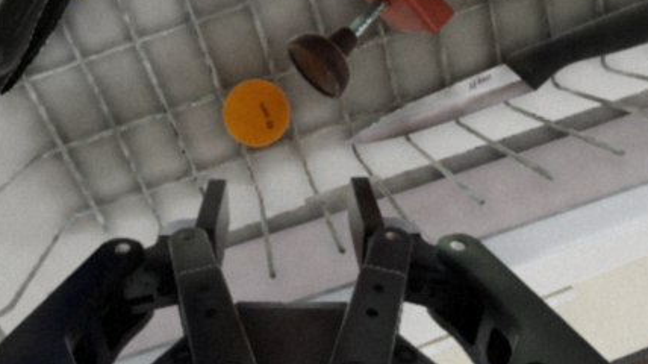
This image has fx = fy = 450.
- Shift the hand to face the red clamp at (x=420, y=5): how much over and up or down?
[a] 0.06 m right, 0.07 m down
[b] 0.06 m right, 0.07 m up
[c] 0.06 m left, 0.07 m up
[d] 0.06 m left, 0.07 m down
- b
- gripper has to go left to reach the kitchen knife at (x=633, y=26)?
[a] No
[b] Yes
- a
- Given the gripper's current pointing direction, how far ahead of the fingertips is the red clamp?
[a] 0.06 m
[b] 0.03 m
- a
- In gripper coordinates, how is the spot at (x=52, y=15) offset from the fingertips?
[a] 0.13 m right, 0.06 m down, 0.09 m forward
[b] 0.13 m left, 0.06 m up, 0.09 m forward
[c] 0.13 m right, 0.06 m up, 0.09 m forward
[d] 0.13 m left, 0.06 m down, 0.09 m forward
- b
